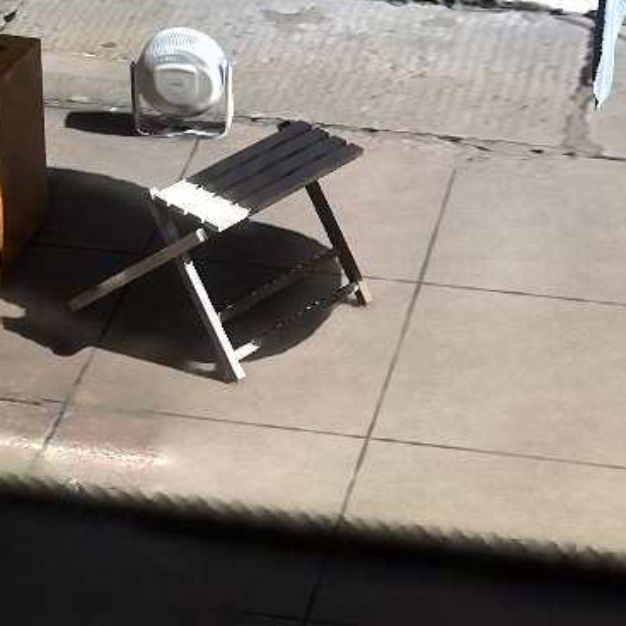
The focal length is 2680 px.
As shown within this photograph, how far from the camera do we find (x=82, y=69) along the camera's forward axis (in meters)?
5.39

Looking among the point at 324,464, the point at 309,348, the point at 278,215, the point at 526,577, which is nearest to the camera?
the point at 526,577

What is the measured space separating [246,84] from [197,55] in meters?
0.31

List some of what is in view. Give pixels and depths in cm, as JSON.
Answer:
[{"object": "slatted seat", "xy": [263, 181], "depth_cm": 441.2}, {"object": "small white appliance", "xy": [186, 86], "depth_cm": 506.6}]

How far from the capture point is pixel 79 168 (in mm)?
5062

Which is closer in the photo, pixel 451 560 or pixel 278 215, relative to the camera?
pixel 451 560

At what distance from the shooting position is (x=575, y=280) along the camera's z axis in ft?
15.47

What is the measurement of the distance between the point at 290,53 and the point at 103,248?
829 millimetres

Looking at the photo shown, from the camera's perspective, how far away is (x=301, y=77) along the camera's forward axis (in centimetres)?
535.9

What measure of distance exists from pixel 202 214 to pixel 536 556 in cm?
79.5

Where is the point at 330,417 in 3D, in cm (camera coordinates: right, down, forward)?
(2.8, 16.9, 434.3)

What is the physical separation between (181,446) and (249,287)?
513 millimetres

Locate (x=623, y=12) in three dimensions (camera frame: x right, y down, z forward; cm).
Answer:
(50.9, -49.3, 438.8)

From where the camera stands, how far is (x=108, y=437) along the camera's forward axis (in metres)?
4.28

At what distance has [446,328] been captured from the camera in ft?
15.04

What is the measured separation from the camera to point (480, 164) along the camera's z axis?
5058mm

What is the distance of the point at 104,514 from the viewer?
13.434 ft

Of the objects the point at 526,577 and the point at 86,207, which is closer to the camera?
the point at 526,577
